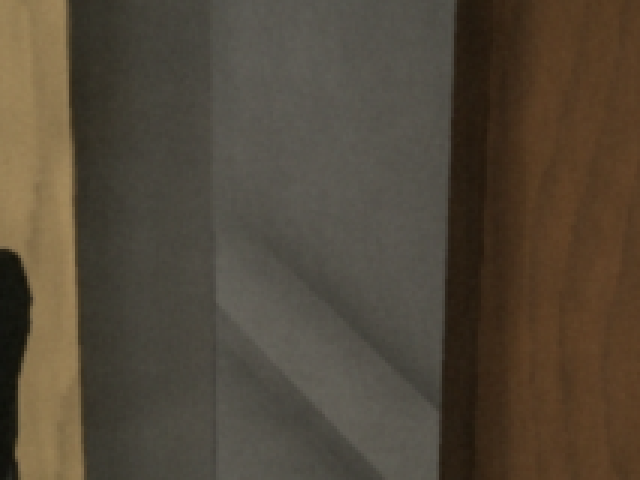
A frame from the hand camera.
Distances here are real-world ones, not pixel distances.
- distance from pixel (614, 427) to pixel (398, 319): 5.7 cm.
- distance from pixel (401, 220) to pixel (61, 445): 12.1 cm.
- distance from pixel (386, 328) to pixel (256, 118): 3.6 cm.
